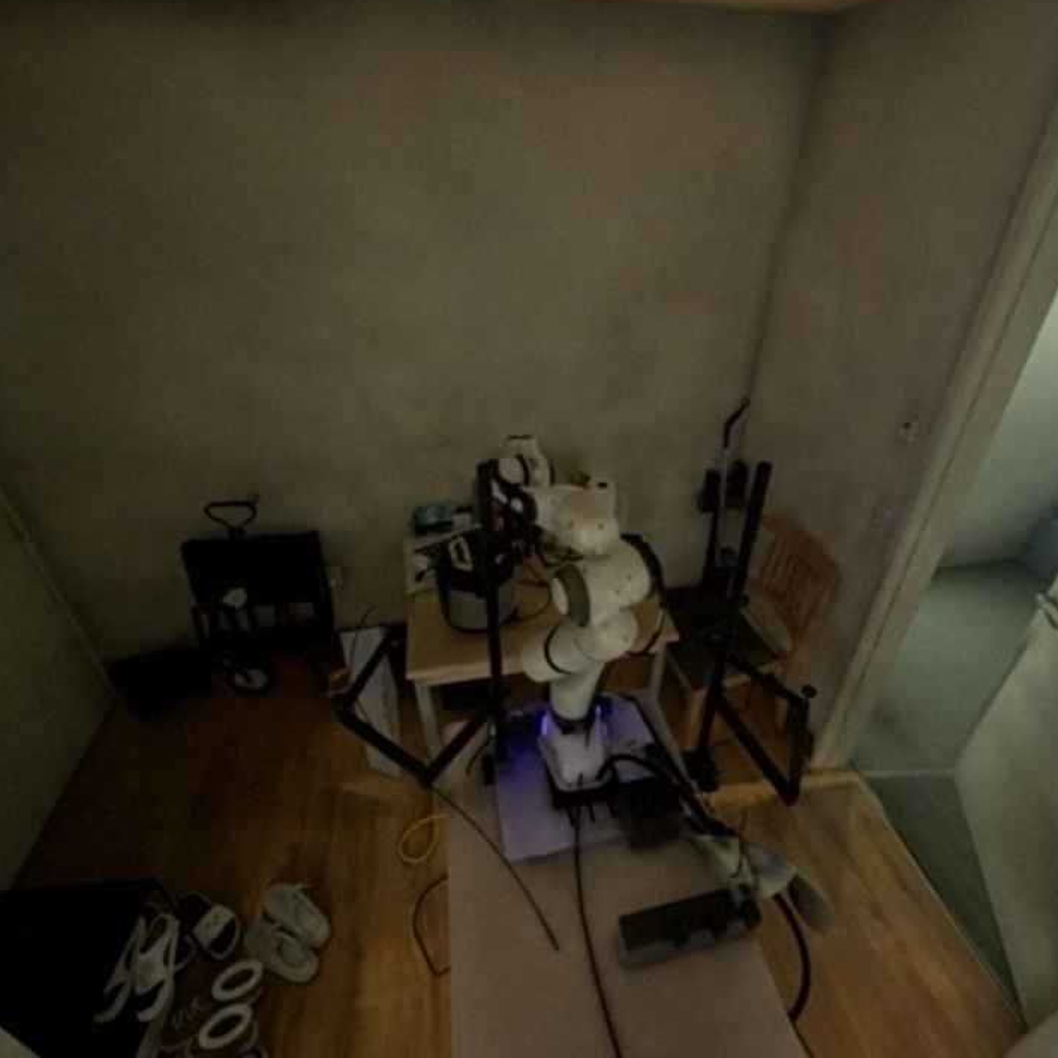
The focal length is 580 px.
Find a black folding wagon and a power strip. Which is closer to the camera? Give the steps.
Black folding wagon: pixel (249, 567), depth ≈ 238.8 cm
Power strip: pixel (711, 917), depth ≈ 111.4 cm
Compare the depths: 111.4 < 238.8
Closer to the camera: power strip
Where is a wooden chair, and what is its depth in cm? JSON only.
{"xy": [759, 646], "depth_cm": 233.2}
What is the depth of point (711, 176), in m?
2.114
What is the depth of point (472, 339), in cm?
223.6
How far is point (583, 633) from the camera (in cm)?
112.8
